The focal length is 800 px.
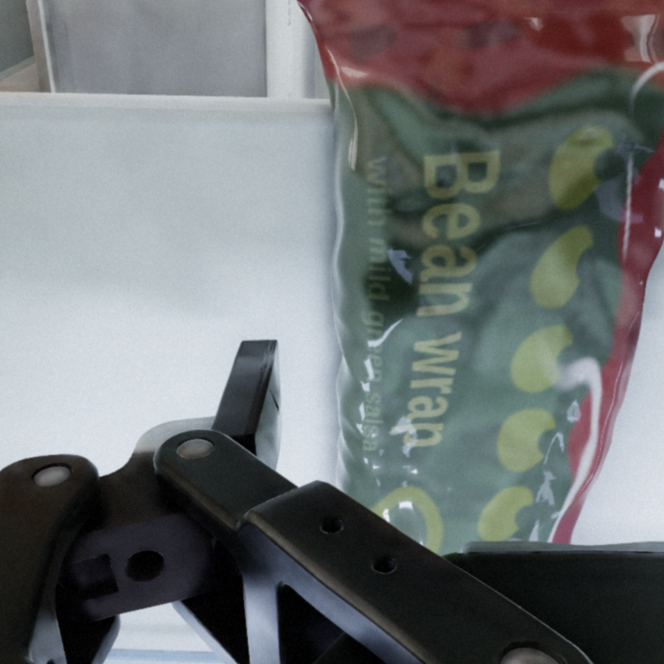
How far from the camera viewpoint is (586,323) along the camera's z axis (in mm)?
159

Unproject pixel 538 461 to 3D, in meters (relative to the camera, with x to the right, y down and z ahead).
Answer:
(0.046, 0.029, 0.179)

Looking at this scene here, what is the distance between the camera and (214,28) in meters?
0.266

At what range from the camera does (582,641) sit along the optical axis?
82mm

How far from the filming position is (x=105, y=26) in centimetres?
25.7

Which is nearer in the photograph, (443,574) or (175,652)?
(443,574)

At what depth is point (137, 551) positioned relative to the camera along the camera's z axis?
10.9 centimetres

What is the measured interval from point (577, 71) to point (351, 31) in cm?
4.4

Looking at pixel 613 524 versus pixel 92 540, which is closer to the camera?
pixel 92 540

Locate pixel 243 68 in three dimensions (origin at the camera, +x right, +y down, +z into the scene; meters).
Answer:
(-0.030, -0.090, 0.274)

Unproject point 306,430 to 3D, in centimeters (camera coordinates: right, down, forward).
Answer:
(-0.6, 2.5, 20.4)

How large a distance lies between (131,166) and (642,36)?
0.341 feet

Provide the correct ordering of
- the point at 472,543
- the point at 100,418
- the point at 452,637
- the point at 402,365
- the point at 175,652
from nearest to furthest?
the point at 452,637 → the point at 472,543 → the point at 402,365 → the point at 100,418 → the point at 175,652

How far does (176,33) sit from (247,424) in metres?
0.185

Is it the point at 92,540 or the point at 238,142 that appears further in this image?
the point at 238,142

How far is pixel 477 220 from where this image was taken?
0.156m

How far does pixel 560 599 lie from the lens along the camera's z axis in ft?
0.287

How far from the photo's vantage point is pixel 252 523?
0.299ft

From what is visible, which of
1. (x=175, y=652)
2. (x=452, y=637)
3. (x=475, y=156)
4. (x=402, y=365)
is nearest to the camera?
(x=452, y=637)

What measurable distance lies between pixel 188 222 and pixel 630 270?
0.306 feet

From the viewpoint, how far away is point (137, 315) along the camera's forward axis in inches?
7.45

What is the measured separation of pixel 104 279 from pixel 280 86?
0.145 m
